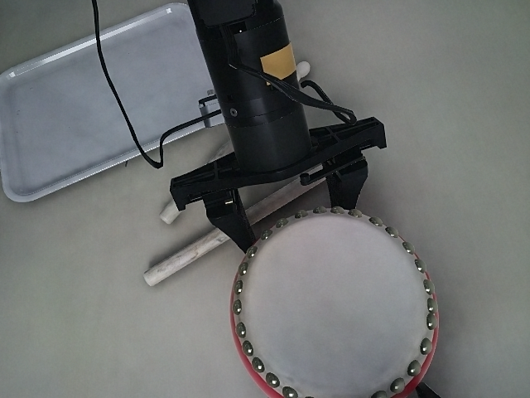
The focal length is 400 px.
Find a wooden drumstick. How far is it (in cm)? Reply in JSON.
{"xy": [187, 253], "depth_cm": 35.9}
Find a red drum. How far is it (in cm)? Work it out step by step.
Location: (343, 309)
Edges: (230, 301), (437, 301)
Apparent size = 437 - 230 = 207 px
Real size ≈ 12.2 cm
Distance = focal length × real size / apparent size = 400 × 12.2 / 207 = 23.6 cm
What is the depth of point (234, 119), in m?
0.267
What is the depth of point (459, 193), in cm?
36.4
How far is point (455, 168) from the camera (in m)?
0.374
